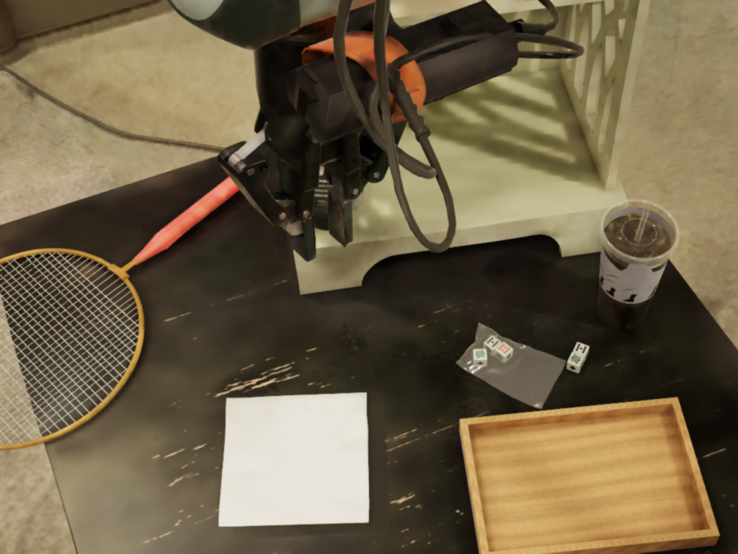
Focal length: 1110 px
<question>what is distance between the wooden tray wall at pixel (535,416) and the white paper at pixel (306,473)
(Unit: meters) Tell me briefly.</question>
<answer>approx 0.27m</answer>
<question>Report the depth value at the clear packet at pixel (499,356). (Unit: meters) Tell me briefly.</question>
<answer>The camera is 1.33m from the clear packet at pixel (499,356).</answer>
<question>Work out how far the white paper at pixel (306,473) is from the camera's viewpoint. (Unit: meters) Tell me briefly.</question>
<answer>Its depth is about 1.26m.</answer>
<question>The wooden tray wall at pixel (535,416) — depth in meters? Tell me briefly.</question>
<answer>Roughly 1.26m from the viewpoint.</answer>
<question>Work out how far the racket at pixel (156,243) is from the camera's viewpoint. (Unit: meters) Tell me briefly.</question>
<answer>Somewhere near 1.45m.</answer>
<question>What is the depth separation between point (488,501) and point (520,254), the farther of the two in meters? Tell me briefly.</question>
<answer>0.22m farther.</answer>
